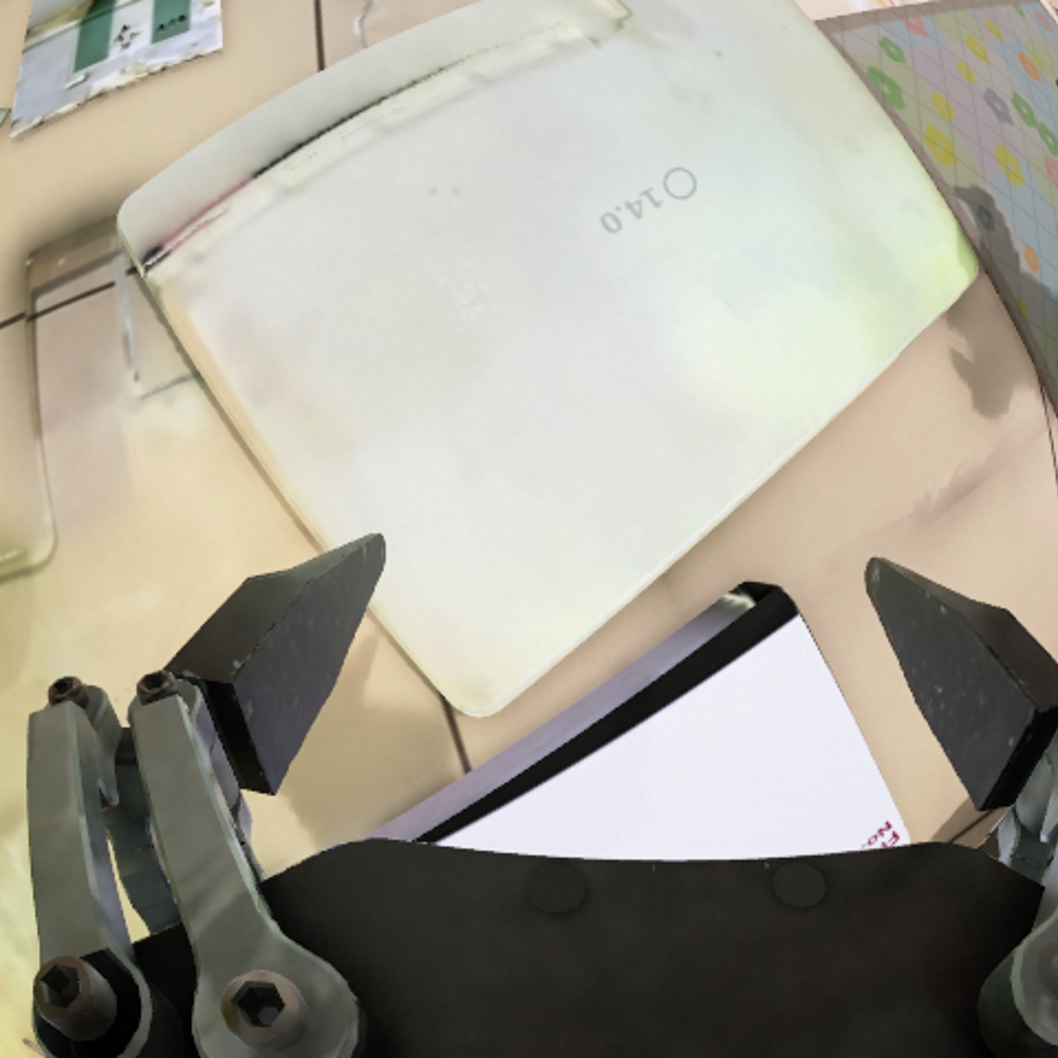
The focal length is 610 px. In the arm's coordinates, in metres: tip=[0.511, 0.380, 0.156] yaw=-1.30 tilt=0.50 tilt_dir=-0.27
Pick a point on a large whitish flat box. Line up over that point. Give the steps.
Large whitish flat box: pixel (600, 197)
Going straight down, the gripper lands at: (546, 528)
Offset right in the picture ≈ 0.013 m
Offset up in the picture ≈ 0.132 m
Picture right, in the arm's axes = (cos(yaw), sin(yaw)) = (cos(-1.30), sin(-1.30)) = (0.267, -0.964)
Picture up, in the arm's axes = (-sin(yaw), cos(yaw)) = (0.964, 0.267)
Move = offset right × picture right + offset up × picture up = 0.013 × (0.267, -0.964) + 0.132 × (0.964, 0.267) = (0.131, 0.023) m
New position = tip + move = (0.511, 0.380) + (0.131, 0.023) = (0.642, 0.403) m
Length of the move = √(0.131² + 0.023²) = 0.133 m
Lined up before the move (within 0.02 m)? 0.133 ≥ 0.02, so no
